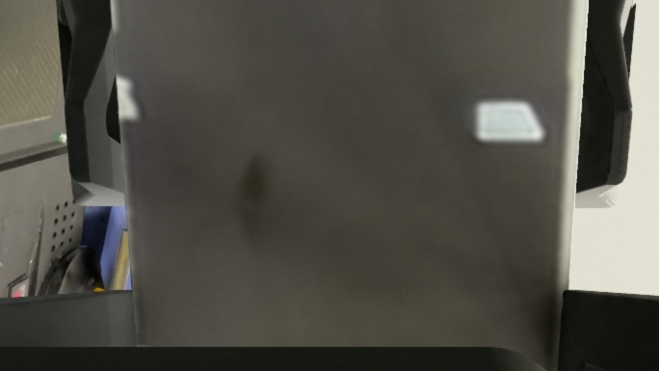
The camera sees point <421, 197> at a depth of 13.8 cm.
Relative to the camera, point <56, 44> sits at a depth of 36.4 cm.
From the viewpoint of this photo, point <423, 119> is 13.5 cm away.
